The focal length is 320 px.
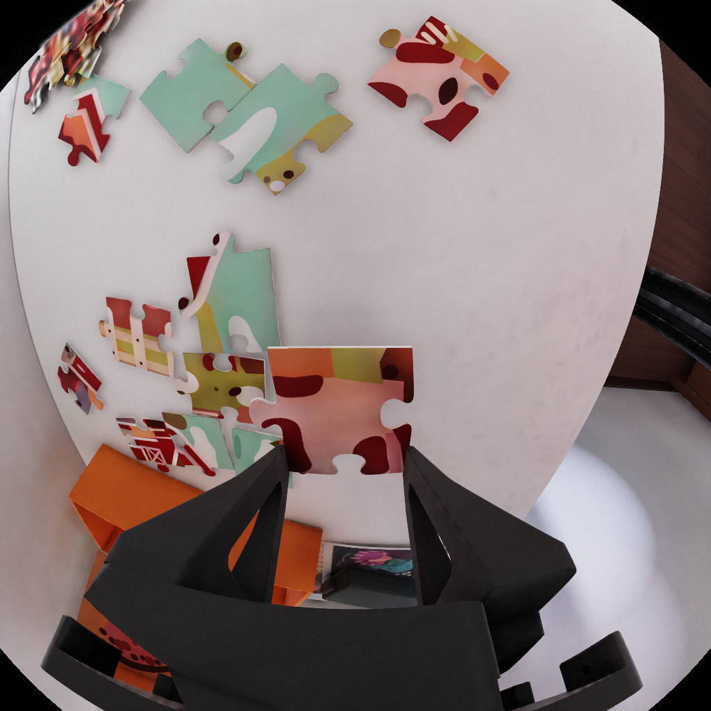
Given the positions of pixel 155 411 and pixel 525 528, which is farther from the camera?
pixel 155 411

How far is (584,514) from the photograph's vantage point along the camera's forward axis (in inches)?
18.67

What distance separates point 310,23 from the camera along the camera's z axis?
0.289 ft

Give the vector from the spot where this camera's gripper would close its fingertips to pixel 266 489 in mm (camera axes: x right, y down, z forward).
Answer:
(-23, 1, -30)

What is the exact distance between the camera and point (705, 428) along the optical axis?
70.7 centimetres

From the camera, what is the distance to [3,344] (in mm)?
139

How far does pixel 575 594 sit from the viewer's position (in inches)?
12.80

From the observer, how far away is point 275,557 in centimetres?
9.2

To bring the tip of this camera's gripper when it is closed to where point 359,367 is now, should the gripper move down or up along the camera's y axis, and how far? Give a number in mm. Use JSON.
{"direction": "up", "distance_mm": 36}

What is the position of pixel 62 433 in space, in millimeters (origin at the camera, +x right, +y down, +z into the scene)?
(-289, 77, 212)

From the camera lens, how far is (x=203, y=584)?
4.6 cm

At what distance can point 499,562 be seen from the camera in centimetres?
4.3

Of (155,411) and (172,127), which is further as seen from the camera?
(155,411)

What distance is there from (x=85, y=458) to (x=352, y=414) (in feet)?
1.048

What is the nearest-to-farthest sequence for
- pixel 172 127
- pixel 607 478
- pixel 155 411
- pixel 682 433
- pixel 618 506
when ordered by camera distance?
1. pixel 172 127
2. pixel 155 411
3. pixel 618 506
4. pixel 607 478
5. pixel 682 433

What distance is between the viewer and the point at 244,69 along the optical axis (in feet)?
0.326

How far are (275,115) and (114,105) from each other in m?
0.101

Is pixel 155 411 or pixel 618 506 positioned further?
pixel 618 506

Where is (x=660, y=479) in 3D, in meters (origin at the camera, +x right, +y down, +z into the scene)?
(0.825, 0.335, 0.525)

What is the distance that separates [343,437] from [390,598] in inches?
11.55

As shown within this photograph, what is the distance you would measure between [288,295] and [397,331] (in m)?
0.058

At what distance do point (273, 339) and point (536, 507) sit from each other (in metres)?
0.607

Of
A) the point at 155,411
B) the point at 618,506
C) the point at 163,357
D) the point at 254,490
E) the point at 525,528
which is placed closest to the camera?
the point at 525,528

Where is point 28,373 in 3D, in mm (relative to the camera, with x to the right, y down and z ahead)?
(-282, 15, 169)

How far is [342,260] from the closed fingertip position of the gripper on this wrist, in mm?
89

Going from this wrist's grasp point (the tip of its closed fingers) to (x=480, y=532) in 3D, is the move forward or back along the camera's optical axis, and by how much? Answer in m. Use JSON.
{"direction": "back", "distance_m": 0.065}

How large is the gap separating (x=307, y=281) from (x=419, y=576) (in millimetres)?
133
